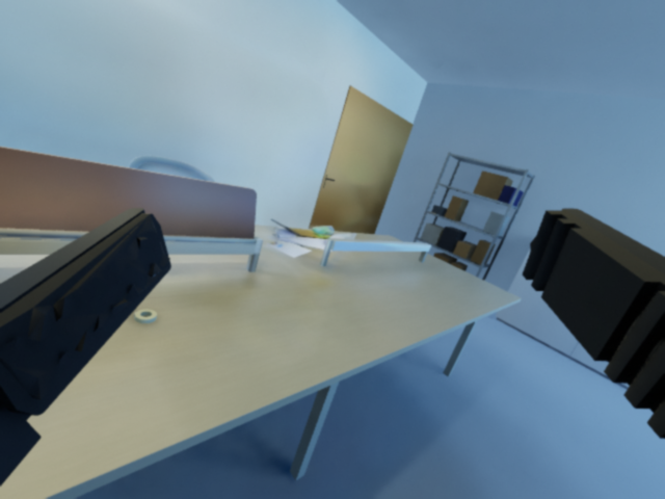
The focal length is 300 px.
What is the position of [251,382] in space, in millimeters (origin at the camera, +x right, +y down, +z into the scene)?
(-175, 288, 657)

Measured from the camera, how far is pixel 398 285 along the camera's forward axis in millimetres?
1550

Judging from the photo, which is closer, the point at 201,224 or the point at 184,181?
the point at 184,181

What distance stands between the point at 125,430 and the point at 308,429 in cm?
84.7

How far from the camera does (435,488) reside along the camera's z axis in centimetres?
138.9

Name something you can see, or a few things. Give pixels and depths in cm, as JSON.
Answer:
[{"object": "white paper sheet", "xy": [290, 248], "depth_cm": 157.2}, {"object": "sheets", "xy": [312, 242], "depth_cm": 178.3}]

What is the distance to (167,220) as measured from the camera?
904 millimetres

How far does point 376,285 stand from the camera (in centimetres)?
145.4

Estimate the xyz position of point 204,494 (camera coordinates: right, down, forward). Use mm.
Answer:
(-463, 884, 1093)

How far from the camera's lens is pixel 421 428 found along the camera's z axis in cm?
170.3

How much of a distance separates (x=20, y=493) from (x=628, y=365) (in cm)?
61.6

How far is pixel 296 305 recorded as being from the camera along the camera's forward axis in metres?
1.037

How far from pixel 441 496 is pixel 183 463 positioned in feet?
3.662

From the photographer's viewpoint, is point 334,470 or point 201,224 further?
point 334,470

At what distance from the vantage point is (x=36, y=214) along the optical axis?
704 millimetres

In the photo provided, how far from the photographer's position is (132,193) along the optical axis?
2.675 ft

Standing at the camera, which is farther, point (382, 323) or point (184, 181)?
point (382, 323)

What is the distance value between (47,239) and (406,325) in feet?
3.591
